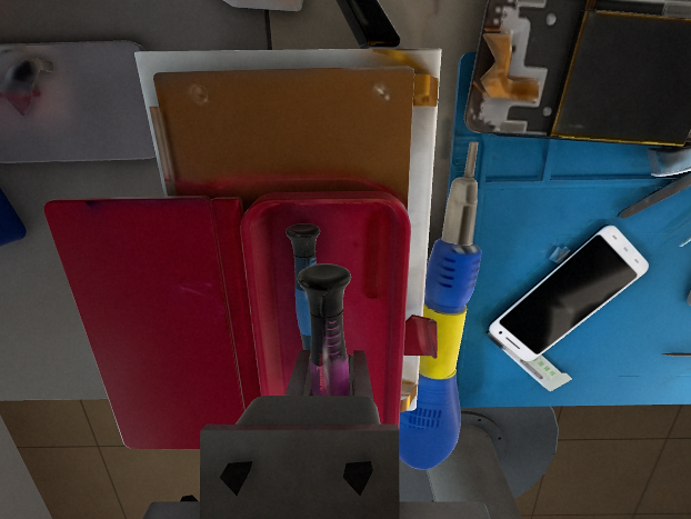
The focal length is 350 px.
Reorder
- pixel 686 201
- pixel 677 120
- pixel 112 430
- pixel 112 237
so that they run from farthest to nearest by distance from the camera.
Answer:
pixel 112 430, pixel 686 201, pixel 677 120, pixel 112 237

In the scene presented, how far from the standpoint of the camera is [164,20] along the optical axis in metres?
0.223

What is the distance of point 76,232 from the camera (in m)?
0.175

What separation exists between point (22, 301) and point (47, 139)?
0.148 metres

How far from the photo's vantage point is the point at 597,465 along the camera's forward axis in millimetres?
1410

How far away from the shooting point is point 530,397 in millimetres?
330

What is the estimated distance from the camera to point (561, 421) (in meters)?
1.326

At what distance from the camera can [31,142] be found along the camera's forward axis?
0.795 feet

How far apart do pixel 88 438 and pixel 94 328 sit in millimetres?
1606

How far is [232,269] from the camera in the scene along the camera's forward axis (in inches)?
7.13

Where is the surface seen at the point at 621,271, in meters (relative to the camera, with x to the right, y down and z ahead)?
(0.219, 0.010, 0.274)

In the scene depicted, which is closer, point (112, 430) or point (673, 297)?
point (673, 297)

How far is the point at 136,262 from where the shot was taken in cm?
18.0

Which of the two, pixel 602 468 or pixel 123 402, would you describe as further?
pixel 602 468

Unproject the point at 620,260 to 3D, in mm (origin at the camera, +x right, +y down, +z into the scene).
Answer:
(216, 1, 271)

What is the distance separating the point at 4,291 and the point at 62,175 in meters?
0.123

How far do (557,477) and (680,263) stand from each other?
1591 millimetres

